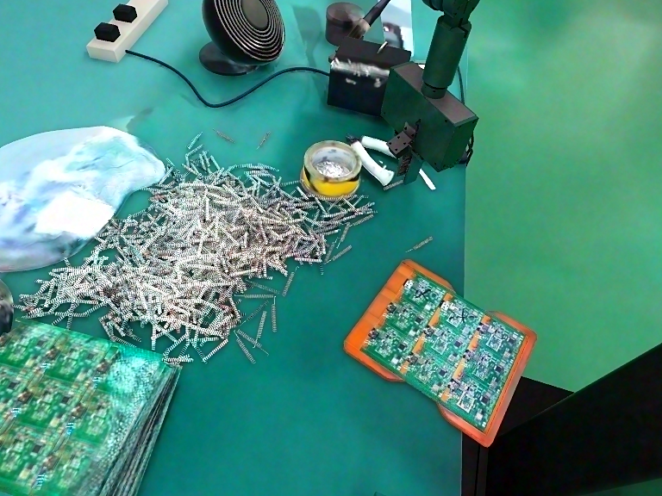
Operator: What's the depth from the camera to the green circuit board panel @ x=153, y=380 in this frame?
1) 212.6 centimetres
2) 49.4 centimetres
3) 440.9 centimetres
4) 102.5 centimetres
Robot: 2)
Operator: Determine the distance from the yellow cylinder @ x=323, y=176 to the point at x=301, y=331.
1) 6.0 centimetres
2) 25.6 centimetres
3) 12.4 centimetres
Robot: 2)
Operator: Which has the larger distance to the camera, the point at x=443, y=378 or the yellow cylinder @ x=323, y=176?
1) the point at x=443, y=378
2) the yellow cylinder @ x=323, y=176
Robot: 2)
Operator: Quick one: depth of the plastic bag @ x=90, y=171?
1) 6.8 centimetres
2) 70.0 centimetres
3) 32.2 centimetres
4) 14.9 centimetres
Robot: 2)
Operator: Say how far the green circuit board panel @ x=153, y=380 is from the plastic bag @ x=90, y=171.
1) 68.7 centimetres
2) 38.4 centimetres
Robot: 2)
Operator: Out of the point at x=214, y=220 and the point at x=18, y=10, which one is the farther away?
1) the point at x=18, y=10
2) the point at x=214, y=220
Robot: 1)
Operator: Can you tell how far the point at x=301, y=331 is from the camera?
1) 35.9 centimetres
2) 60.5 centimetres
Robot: 2)
